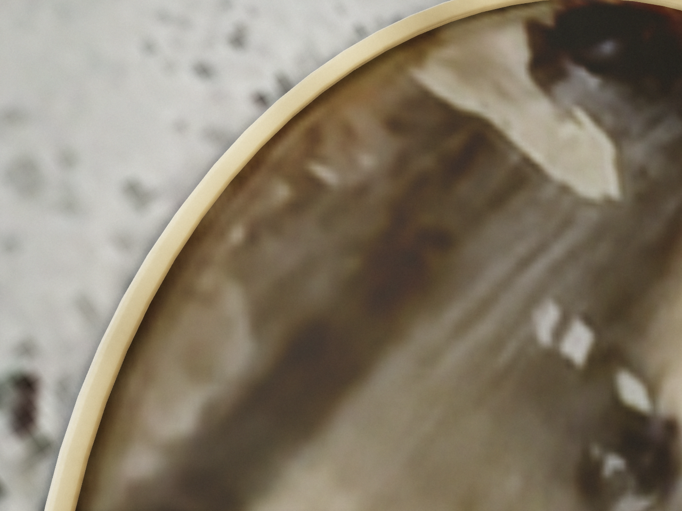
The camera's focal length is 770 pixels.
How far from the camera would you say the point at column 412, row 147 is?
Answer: Roughly 17.2cm from the viewpoint.
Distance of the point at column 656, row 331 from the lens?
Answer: Roughly 18.9cm.
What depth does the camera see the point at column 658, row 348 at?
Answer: 18.8cm from the camera.
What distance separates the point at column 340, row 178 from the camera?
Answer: 16.4cm.
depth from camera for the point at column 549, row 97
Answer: Maybe 18.9cm.
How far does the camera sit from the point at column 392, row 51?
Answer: It's roughly 17.5cm from the lens.
